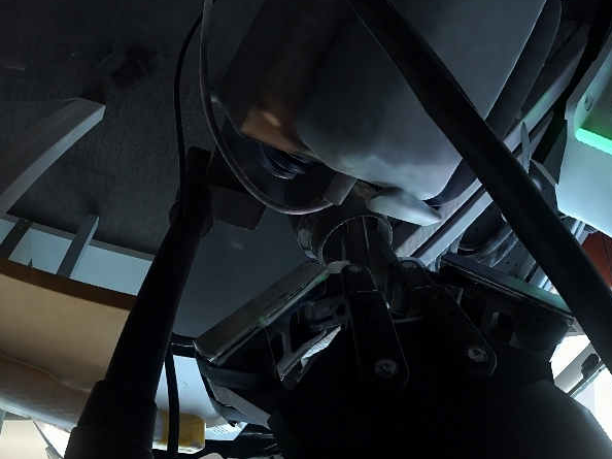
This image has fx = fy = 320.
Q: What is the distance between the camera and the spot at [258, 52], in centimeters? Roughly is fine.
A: Around 12 centimeters.
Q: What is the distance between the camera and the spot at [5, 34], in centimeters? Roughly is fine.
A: Around 54 centimeters.
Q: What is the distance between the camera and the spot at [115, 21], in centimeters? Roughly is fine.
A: Around 67 centimeters.
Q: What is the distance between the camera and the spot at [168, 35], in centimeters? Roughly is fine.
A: Around 74 centimeters.
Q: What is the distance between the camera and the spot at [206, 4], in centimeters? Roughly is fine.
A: Around 13 centimeters.
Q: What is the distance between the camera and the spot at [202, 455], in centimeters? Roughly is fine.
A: Around 52 centimeters.
